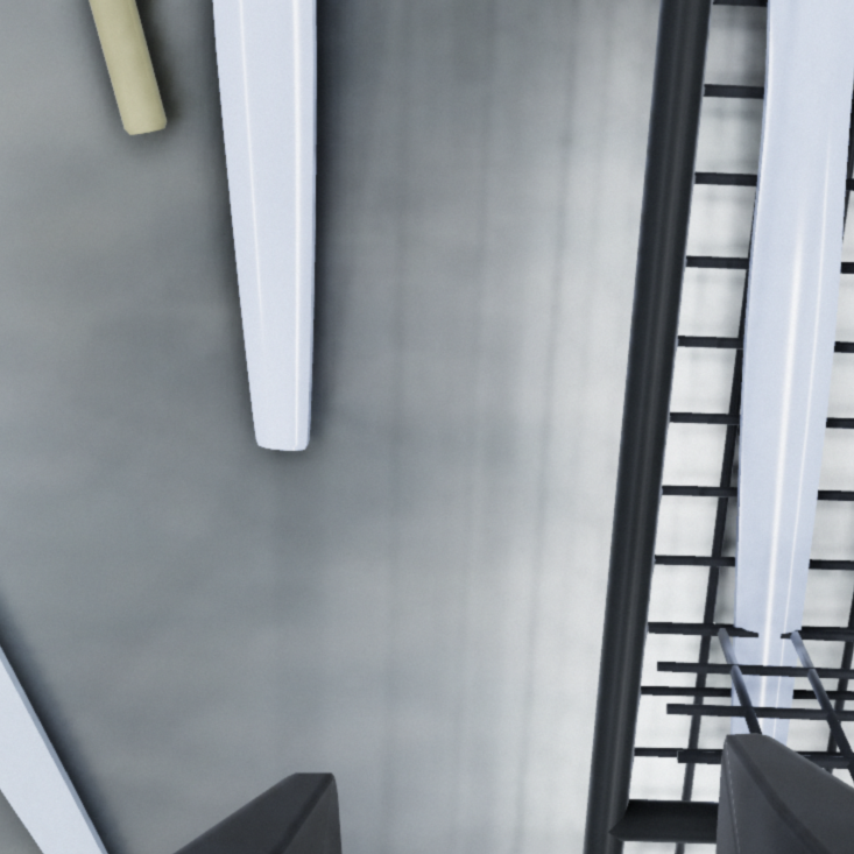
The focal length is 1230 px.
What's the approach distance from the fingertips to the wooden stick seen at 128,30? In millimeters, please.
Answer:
72 mm from the fingertips.
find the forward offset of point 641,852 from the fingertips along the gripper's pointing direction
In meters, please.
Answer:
Close to 0.079 m.
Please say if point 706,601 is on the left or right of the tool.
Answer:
Easy: right.
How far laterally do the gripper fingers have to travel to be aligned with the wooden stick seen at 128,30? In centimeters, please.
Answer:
About 4.3 cm to the left, I think.
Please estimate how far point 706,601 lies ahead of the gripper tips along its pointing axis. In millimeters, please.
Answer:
That'd be 76 mm.
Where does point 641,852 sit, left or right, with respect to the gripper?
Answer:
It's right for point 641,852.
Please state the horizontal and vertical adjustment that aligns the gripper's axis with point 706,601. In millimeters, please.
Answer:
The gripper should go 23 mm to the right and 22 mm down.
